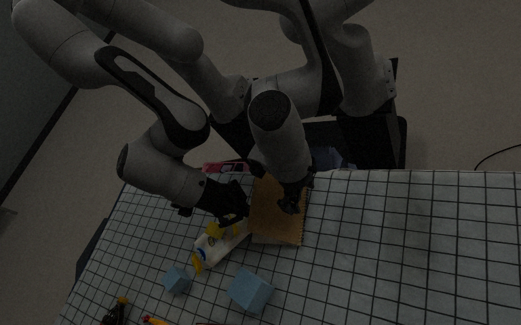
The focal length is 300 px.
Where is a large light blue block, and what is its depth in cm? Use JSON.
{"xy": [247, 288], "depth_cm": 68.9}
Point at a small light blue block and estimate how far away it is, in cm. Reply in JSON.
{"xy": [178, 279], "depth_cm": 81.2}
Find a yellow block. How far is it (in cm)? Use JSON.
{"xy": [218, 233], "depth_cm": 80.8}
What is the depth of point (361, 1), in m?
0.62
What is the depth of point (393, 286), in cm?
62.3
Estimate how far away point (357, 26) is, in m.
0.72
